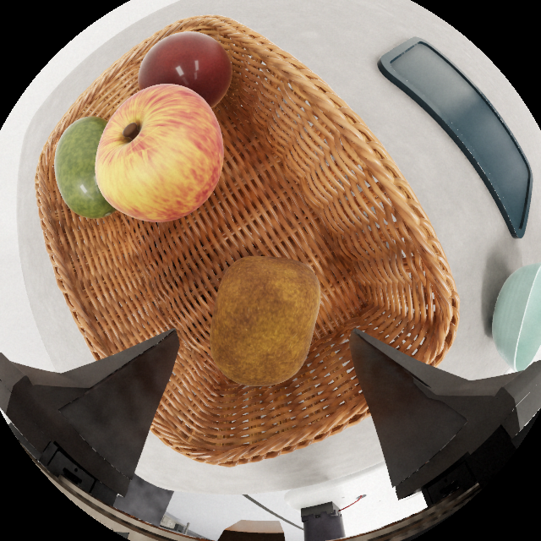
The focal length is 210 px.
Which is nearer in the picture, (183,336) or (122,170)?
(122,170)

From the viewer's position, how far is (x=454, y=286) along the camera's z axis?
0.08 meters

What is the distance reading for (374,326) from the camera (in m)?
0.12

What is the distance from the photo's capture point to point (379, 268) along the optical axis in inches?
4.25

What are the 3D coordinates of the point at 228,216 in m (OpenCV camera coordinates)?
(-0.027, -0.035, 0.130)

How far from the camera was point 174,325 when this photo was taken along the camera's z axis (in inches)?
5.53

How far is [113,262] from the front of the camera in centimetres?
12.4

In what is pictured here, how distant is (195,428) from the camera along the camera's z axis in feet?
0.36

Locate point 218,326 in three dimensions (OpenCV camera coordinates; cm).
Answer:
(-2.4, 2.6, 9.1)

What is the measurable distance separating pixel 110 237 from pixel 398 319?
0.21 metres

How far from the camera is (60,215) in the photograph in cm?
9.5

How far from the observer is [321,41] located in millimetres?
120

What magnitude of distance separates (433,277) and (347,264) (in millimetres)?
58

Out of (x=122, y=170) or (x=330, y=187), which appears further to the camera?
(x=330, y=187)

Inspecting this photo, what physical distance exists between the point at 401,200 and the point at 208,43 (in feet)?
0.45

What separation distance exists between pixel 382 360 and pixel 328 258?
78mm

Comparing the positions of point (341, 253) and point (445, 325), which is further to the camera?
point (341, 253)
